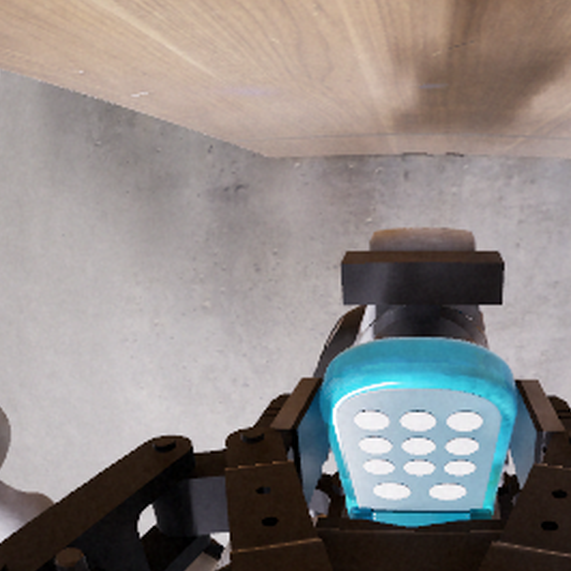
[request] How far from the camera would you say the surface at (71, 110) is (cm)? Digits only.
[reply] 102.4
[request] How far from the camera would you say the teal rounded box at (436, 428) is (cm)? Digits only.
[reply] 13.5
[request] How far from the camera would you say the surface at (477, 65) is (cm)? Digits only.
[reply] 33.5
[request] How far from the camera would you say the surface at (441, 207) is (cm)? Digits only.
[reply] 89.1
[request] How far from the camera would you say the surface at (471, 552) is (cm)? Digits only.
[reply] 6.9
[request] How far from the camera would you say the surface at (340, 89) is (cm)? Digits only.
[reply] 42.8
